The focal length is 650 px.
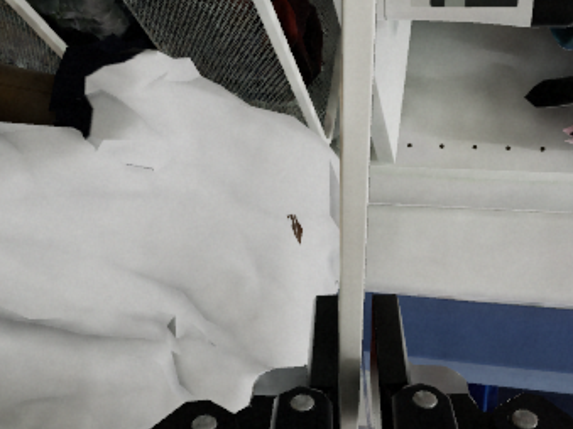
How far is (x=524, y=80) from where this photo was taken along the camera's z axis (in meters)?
0.629

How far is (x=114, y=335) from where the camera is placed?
1.516 ft

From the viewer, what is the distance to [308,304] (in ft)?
1.632

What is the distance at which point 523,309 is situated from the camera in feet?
1.897

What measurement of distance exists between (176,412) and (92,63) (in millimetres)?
361

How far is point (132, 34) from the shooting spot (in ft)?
2.195

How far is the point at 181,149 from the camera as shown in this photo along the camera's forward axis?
45.8 centimetres

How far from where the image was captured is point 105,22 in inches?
24.55

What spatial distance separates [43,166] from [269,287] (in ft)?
0.582

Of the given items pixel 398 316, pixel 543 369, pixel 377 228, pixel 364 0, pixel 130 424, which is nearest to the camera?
pixel 364 0

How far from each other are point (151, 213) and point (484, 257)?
316 millimetres

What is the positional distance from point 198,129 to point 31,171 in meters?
0.112

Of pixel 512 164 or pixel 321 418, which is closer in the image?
pixel 321 418

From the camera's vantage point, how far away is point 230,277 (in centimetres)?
48.2

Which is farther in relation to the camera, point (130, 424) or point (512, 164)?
point (512, 164)

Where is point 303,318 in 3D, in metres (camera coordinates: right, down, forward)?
(0.013, 0.079, 0.492)

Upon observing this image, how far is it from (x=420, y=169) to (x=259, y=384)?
20.19 inches

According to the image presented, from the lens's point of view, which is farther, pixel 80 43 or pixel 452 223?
pixel 80 43

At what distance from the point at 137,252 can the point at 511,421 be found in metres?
0.382

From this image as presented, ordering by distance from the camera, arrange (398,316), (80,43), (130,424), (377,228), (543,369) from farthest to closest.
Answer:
1. (80,43)
2. (377,228)
3. (543,369)
4. (130,424)
5. (398,316)

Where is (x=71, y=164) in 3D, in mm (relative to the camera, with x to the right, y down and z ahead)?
(-140, -33, 435)

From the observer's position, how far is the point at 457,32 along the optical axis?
0.670 m

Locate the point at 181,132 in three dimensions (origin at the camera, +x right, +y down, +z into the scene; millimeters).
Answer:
(-72, -57, 454)
